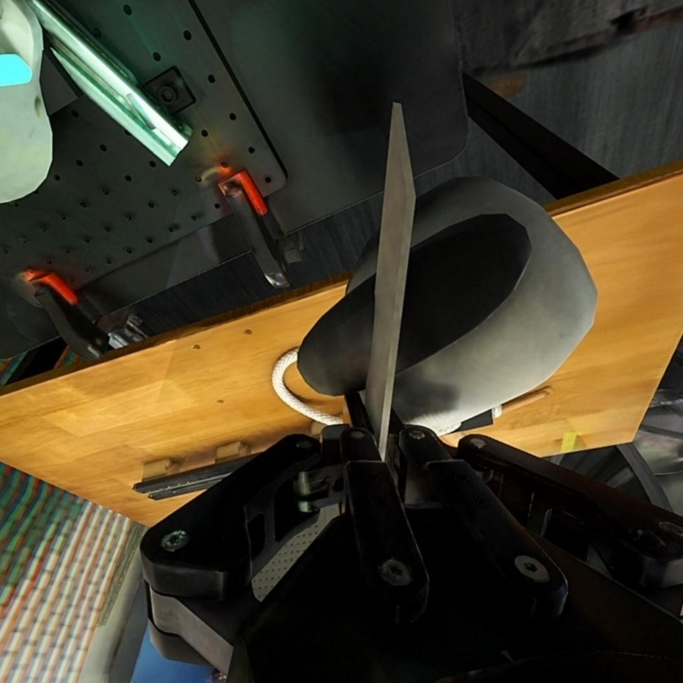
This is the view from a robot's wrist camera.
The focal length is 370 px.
straight-line distance the rounded white headgear at pixel <480, 315> to pixel <615, 192>: 38.0 cm
farther one between the white rope at pixel <304, 409> and pixel <485, 352>: The white rope at pixel <304, 409>
3D distance between pixel <396, 106> and the white rope at pixel <304, 409>: 51.6 cm
the rounded white headgear at pixel <480, 315> depth from viewpoint: 12.9 cm
greater camera distance (pixel <534, 128>, pixel <647, 282>): Pixel <534, 128>
viewer distance to pixel <615, 192>: 39.7 cm
sensor-to-pixel <661, 517> distance: 9.3 cm
